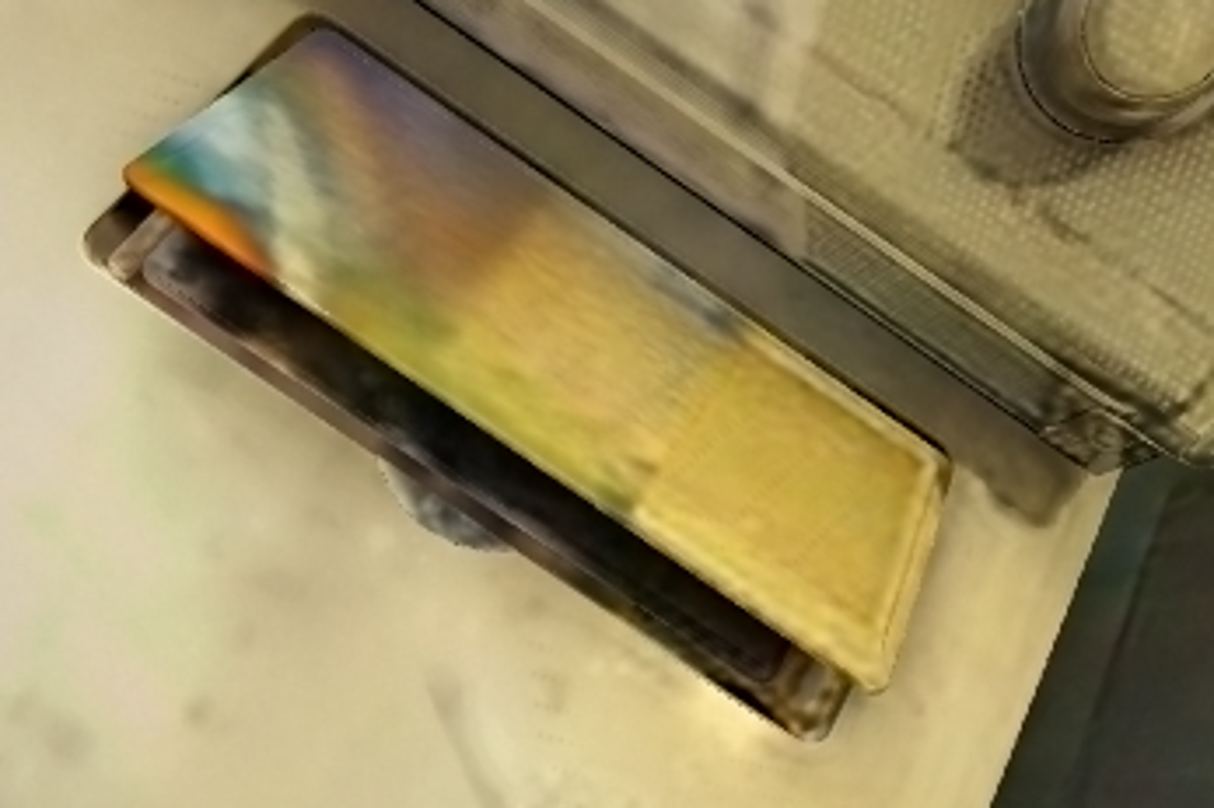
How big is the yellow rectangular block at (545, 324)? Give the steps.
Physical size ≈ 21.5 cm
Edges: (217, 99), (919, 581)
Size in pixels = √((919 − 217)² + (581 − 99)²) = 852 px
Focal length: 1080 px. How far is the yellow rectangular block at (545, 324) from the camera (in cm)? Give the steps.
Depth = focal length × physical size ÷ size in pixels = 1080 × 21.5 ÷ 852 = 27.3 cm
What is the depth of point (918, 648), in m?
0.29
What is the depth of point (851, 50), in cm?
25.8
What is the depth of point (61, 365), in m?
0.26
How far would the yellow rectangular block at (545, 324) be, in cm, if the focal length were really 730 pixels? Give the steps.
Depth = focal length × physical size ÷ size in pixels = 730 × 21.5 ÷ 852 = 18.4 cm
